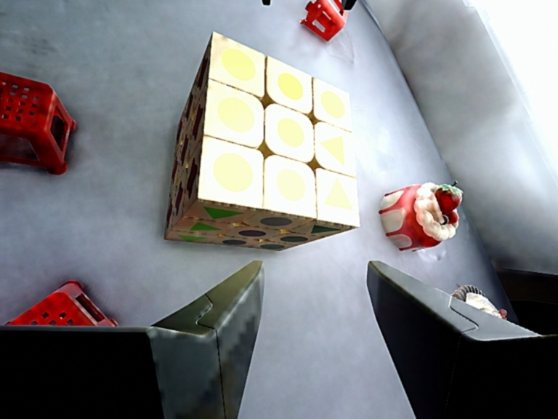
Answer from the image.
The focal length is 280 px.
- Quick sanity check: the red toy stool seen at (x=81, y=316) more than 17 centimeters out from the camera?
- no
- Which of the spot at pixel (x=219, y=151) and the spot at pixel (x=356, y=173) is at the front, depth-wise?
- the spot at pixel (x=219, y=151)
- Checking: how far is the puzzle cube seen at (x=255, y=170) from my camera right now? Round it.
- approximately 13 centimeters
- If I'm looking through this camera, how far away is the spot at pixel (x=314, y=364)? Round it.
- approximately 21 centimeters
